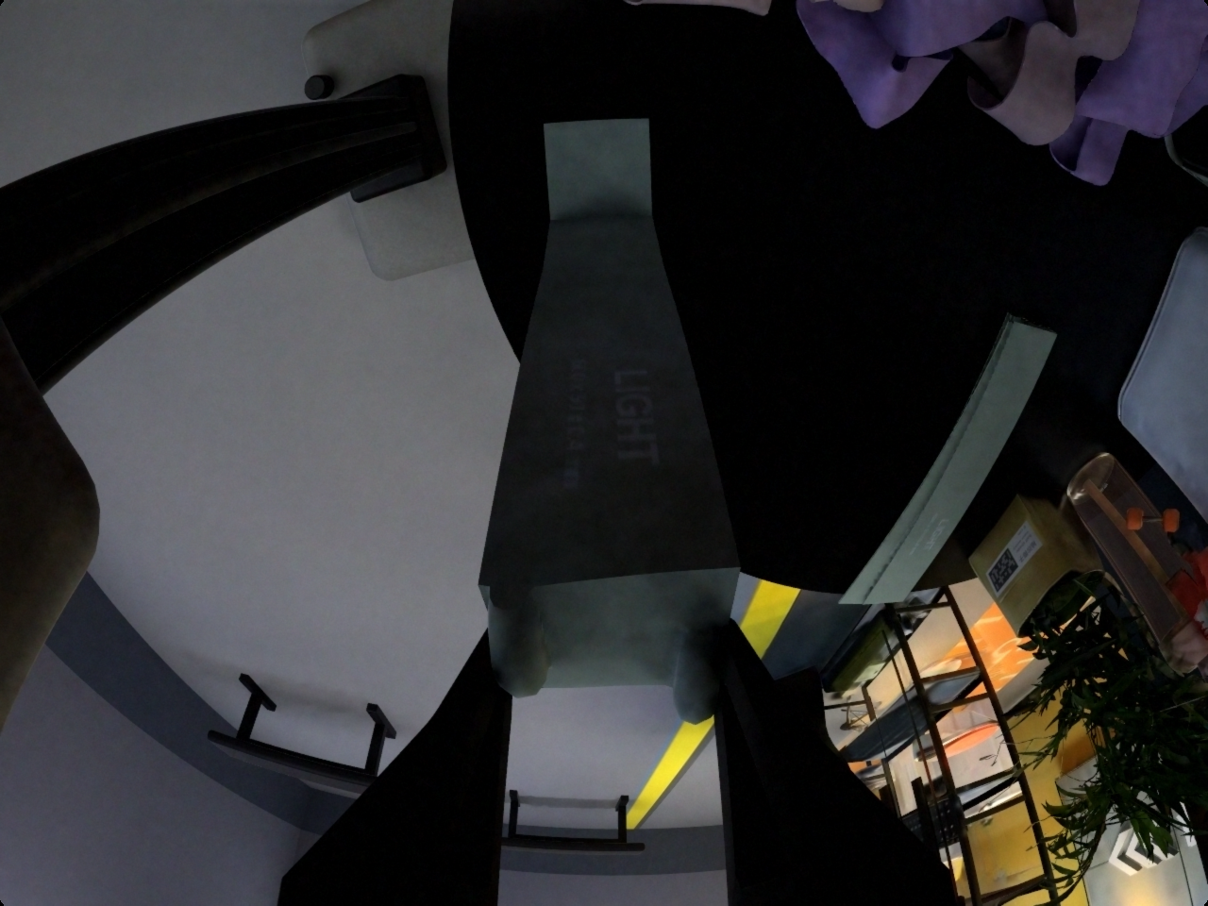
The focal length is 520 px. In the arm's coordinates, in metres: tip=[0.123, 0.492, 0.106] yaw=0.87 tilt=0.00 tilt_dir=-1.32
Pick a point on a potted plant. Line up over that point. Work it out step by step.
Potted plant: at (1042, 575)
Spot straight below the gripper: (608, 297)
Offset right in the image ≈ 0.364 m
Offset up in the image ≈ -0.174 m
Image right, in the arm's axes = (cos(yaw), sin(yaw)) = (cos(0.87), sin(0.87)) = (0.645, 0.764)
Image up, in the arm's axes = (-sin(yaw), cos(yaw)) = (-0.764, 0.645)
Move = offset right × image right + offset up × image up = 0.364 × (0.645, 0.764) + (-0.174) × (-0.764, 0.645) = (0.368, 0.166) m
Target = tip + move = (0.123, 0.492) + (0.368, 0.166) = (0.491, 0.658) m
Length of the move = √(0.368² + 0.166²) = 0.404 m
Already lined up (within 0.02 m)? 0.404 ≥ 0.02, so no
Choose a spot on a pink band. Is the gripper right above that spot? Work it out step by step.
Pink band: at (1040, 98)
Spot straight below the gripper: (608, 297)
Offset right in the image ≈ 0.205 m
Offset up in the image ≈ 0.148 m
Image right, in the arm's axes = (cos(yaw), sin(yaw)) = (cos(0.87), sin(0.87)) = (0.645, 0.764)
Image up, in the arm's axes = (-sin(yaw), cos(yaw)) = (-0.764, 0.645)
Move = offset right × image right + offset up × image up = 0.205 × (0.645, 0.764) + 0.148 × (-0.764, 0.645) = (0.019, 0.252) m
Target = tip + move = (0.123, 0.492) + (0.019, 0.252) = (0.142, 0.744) m
Length of the move = √(0.019² + 0.252²) = 0.253 m
Lined up (within 0.02 m)? 0.253 ≥ 0.02, so no
